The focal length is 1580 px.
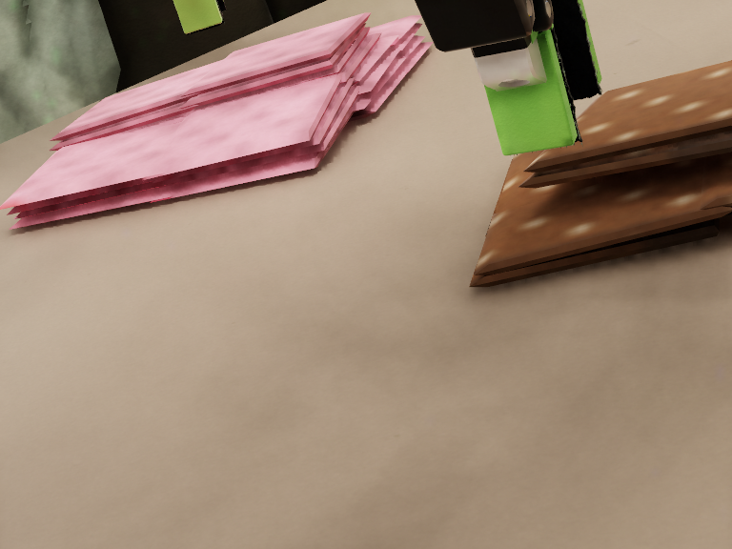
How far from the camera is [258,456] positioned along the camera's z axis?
473 millimetres

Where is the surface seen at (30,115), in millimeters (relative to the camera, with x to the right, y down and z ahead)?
(-254, -120, 1196)

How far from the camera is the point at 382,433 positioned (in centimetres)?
46.3

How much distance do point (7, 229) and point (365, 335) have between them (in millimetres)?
321

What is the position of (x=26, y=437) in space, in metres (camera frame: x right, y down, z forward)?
(-0.116, 0.055, 0.540)

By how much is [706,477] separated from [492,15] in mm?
135

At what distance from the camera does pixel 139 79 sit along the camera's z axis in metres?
1.214

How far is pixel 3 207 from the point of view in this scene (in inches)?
30.55

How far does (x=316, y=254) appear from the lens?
62.2 centimetres

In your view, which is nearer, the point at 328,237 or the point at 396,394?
the point at 396,394

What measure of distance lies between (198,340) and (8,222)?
26.6 cm

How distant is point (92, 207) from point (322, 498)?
364mm

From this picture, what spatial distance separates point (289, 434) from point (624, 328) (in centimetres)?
10.7

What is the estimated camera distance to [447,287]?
0.551 meters

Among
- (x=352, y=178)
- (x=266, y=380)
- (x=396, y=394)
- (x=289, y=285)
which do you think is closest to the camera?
(x=396, y=394)

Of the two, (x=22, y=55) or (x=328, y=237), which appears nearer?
(x=328, y=237)

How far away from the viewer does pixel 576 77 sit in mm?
505

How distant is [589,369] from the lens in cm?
46.1

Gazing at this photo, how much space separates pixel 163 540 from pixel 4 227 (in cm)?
39.2

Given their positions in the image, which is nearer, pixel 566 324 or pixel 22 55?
pixel 566 324

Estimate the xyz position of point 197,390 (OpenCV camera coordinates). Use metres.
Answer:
(-0.057, 0.039, 0.533)

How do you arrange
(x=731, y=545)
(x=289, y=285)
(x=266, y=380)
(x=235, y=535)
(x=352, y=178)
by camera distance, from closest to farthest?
1. (x=731, y=545)
2. (x=235, y=535)
3. (x=266, y=380)
4. (x=289, y=285)
5. (x=352, y=178)

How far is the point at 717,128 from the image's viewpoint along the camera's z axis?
0.516 meters
